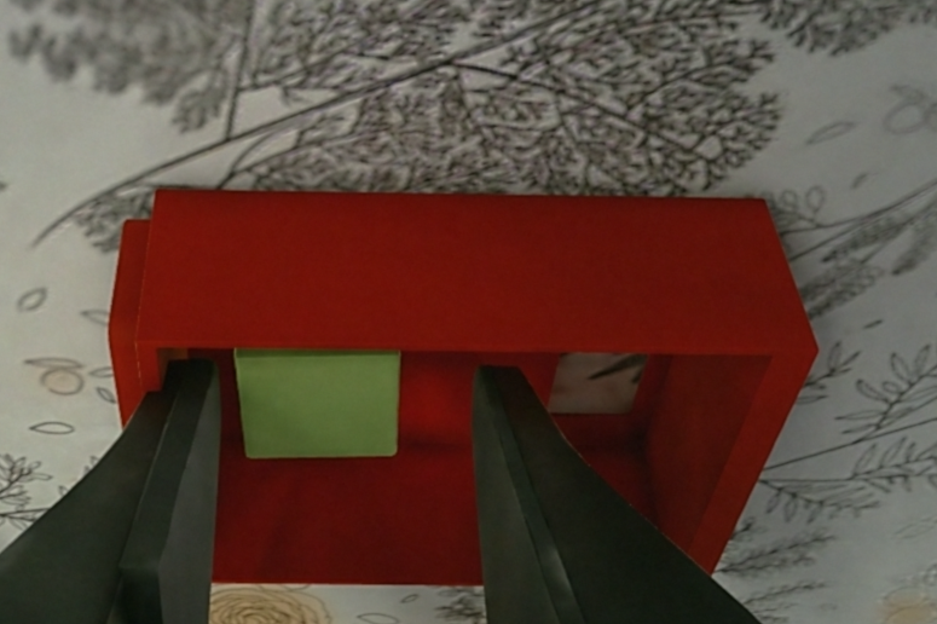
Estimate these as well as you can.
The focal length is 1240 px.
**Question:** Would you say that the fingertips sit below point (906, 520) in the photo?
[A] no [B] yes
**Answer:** A

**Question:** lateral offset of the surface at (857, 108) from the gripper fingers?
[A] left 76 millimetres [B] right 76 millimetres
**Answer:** B

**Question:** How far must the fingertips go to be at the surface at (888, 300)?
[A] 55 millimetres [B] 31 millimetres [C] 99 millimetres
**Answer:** C

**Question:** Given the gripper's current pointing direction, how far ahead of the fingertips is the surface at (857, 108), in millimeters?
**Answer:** 11 millimetres.

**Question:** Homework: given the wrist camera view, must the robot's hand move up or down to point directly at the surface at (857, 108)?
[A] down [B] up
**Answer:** B

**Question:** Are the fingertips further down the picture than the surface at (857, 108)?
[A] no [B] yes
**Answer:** B

